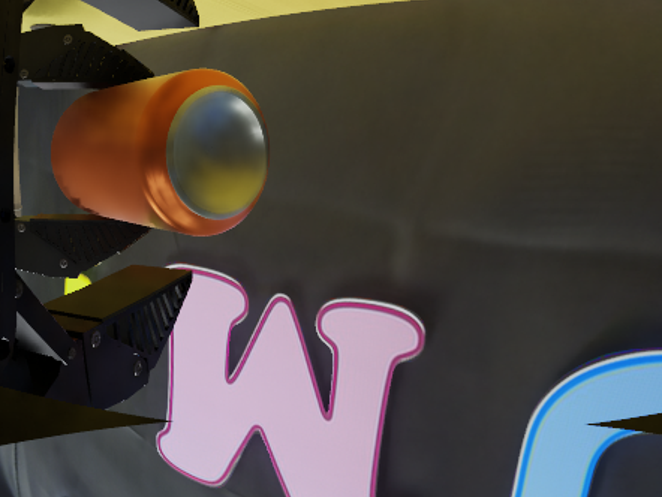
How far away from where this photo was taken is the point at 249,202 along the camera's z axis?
202 millimetres

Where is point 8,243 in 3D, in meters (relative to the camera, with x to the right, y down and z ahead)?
(-0.054, 0.001, 0.073)

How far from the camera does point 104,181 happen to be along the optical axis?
0.625 feet

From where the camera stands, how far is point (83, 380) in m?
0.120

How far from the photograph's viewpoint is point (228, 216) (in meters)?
0.195

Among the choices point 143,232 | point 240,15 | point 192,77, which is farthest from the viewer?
point 240,15

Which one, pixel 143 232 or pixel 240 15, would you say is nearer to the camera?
pixel 143 232

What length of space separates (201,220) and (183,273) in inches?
0.83

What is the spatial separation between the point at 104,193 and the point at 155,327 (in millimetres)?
69

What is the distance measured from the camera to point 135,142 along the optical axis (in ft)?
0.550

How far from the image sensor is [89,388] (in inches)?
4.87

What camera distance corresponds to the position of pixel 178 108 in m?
0.170

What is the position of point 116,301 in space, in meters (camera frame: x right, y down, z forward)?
(-0.066, 0.018, 0.147)

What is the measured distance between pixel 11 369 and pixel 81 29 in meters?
0.184

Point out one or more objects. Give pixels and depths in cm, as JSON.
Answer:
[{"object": "orange pop can", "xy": [216, 132], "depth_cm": 19.4}]

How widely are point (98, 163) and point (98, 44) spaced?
0.073 m

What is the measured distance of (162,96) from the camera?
169mm
